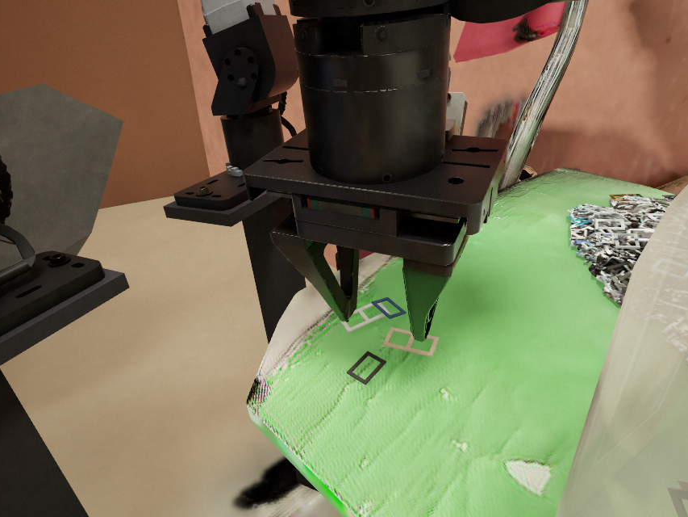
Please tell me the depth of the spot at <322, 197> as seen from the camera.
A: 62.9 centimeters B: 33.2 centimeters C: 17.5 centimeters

C

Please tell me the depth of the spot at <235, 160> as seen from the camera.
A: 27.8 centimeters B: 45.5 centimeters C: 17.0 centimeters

B

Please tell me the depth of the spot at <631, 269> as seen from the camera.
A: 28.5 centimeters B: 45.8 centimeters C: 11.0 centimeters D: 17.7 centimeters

A

